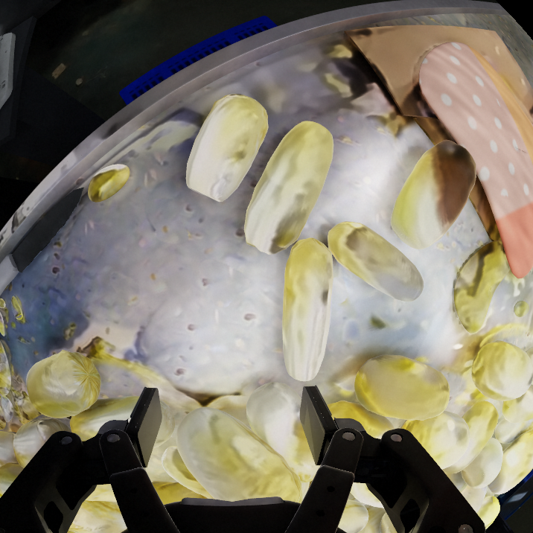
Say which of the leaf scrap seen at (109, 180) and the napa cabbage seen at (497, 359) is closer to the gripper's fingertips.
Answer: The leaf scrap
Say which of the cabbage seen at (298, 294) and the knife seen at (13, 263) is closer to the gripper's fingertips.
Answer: The cabbage
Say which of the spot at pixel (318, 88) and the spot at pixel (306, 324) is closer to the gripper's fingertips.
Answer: The spot at pixel (306, 324)
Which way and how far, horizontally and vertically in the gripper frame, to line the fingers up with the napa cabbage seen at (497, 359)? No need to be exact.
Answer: 32 centimetres to the right and 4 centimetres down
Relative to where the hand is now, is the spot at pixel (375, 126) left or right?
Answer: Right
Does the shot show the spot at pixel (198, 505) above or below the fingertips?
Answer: Below
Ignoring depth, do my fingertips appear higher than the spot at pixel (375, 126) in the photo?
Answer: No
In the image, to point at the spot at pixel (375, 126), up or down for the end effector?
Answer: Up
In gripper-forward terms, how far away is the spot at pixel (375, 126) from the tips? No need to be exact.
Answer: 12 centimetres
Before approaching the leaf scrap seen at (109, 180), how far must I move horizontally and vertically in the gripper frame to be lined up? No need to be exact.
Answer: 12 centimetres to the left and 14 centimetres up
